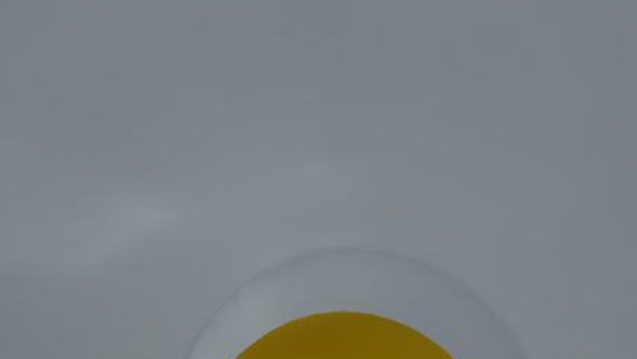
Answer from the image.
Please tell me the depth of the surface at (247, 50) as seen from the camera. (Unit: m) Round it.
The depth is 0.10 m.
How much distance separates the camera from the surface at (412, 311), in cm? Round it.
Depth: 14 cm.
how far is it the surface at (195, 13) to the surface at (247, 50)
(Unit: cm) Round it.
Close to 1 cm.
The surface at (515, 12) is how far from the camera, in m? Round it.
Depth: 0.09 m.
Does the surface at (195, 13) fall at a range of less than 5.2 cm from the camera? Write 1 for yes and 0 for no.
0
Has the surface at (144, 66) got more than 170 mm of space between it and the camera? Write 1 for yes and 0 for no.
0
